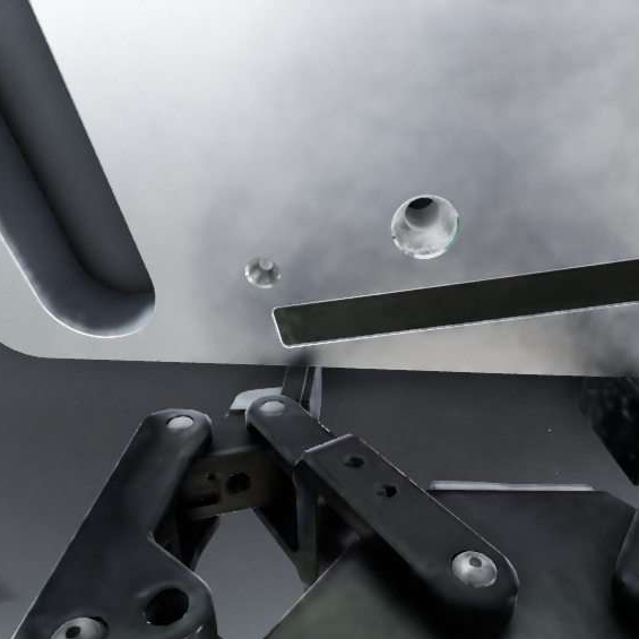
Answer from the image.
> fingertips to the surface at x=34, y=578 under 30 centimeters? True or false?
true
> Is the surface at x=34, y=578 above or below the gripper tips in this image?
below
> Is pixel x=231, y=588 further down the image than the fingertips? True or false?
true
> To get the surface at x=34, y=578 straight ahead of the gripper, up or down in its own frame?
down
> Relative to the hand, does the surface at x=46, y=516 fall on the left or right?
left
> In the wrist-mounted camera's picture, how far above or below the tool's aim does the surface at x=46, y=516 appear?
7 centimeters down
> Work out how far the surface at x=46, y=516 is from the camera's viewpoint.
approx. 21 centimeters
